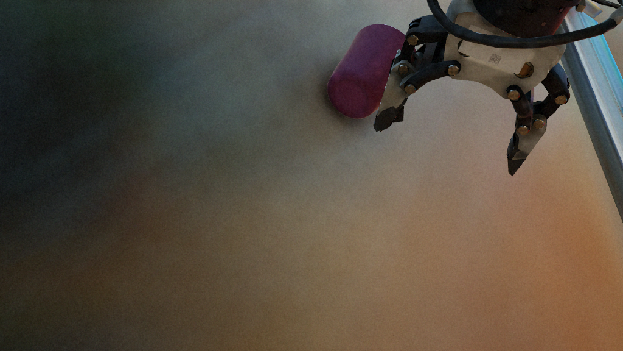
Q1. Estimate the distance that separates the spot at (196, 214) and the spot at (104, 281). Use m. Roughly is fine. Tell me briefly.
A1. ~0.10 meters

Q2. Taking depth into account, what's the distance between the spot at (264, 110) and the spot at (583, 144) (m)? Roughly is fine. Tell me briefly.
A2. Somewhere around 0.63 meters.

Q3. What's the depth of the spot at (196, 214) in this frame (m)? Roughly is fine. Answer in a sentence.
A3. The depth is 0.51 meters.

